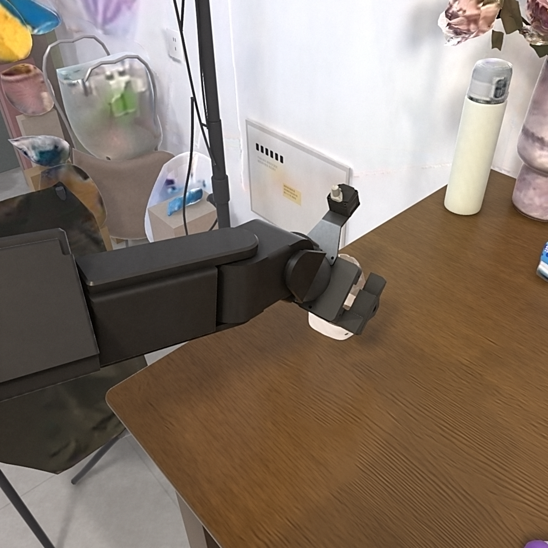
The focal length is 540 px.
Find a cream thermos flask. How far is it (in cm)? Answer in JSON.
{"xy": [462, 178], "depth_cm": 87.7}
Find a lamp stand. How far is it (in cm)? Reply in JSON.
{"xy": [205, 56], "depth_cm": 101.3}
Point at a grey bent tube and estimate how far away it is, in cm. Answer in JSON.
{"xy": [44, 61], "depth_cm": 191.2}
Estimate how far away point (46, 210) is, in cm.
120.9
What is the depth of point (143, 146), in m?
1.935
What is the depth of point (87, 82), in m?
1.721
